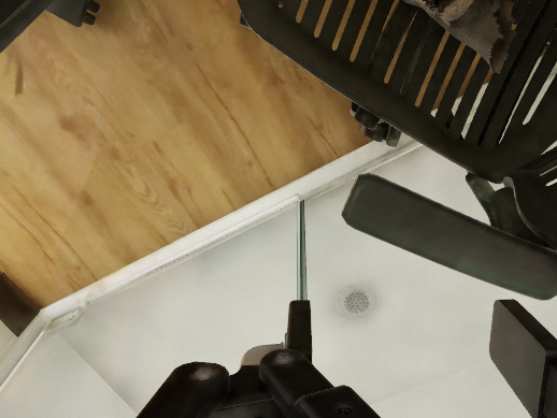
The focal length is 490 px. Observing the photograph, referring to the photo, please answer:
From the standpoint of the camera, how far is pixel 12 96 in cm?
114.1

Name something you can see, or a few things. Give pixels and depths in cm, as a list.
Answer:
- black chair (531, 261): 44.8 cm

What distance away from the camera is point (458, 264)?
1.468 ft

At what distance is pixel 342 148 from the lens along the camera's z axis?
45.25 inches

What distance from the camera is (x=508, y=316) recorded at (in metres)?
0.14

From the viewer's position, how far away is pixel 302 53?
59.5 cm

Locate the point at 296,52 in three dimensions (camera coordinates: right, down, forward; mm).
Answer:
(27, -180, 595)

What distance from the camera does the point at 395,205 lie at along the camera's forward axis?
0.43 m

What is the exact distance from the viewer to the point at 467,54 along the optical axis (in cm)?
62.7

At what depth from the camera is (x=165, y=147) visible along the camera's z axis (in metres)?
1.17
